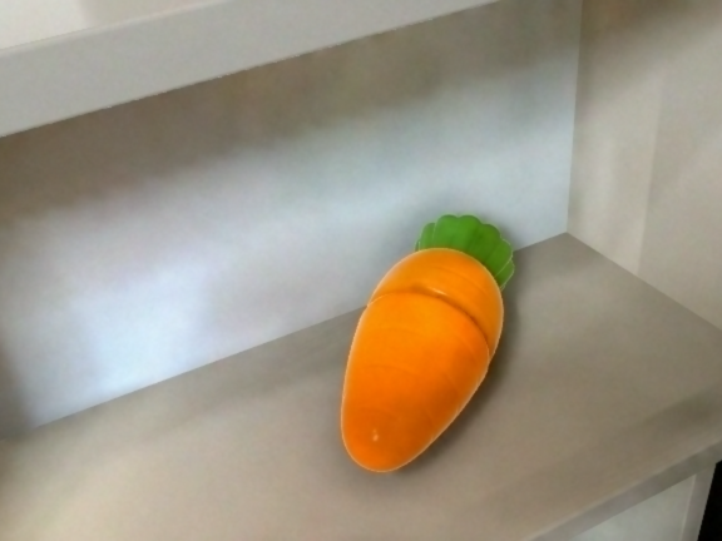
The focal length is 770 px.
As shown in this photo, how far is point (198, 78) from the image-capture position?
0.103 m

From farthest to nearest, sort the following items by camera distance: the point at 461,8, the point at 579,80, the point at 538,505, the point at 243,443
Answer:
1. the point at 579,80
2. the point at 243,443
3. the point at 538,505
4. the point at 461,8

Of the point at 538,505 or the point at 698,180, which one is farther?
the point at 698,180

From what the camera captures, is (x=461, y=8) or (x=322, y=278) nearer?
(x=461, y=8)

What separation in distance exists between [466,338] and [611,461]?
49 mm

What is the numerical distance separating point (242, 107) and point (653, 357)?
0.141 meters

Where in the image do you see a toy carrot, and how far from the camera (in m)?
(391, 376), 0.191 m

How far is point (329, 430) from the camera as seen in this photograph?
22.1 centimetres

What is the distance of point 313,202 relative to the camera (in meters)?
0.239

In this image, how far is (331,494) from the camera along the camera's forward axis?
20.2 centimetres

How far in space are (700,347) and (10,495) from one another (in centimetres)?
20.4

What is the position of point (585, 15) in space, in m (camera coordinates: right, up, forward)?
(0.071, 0.081, 0.249)

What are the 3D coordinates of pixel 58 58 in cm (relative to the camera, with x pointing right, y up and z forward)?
(-3.8, 2.6, 9.4)

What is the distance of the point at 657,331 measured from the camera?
0.244m

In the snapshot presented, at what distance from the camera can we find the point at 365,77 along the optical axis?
22.6 centimetres

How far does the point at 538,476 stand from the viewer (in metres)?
0.202

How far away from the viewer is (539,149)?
0.885 feet

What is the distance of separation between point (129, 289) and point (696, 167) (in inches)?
6.65
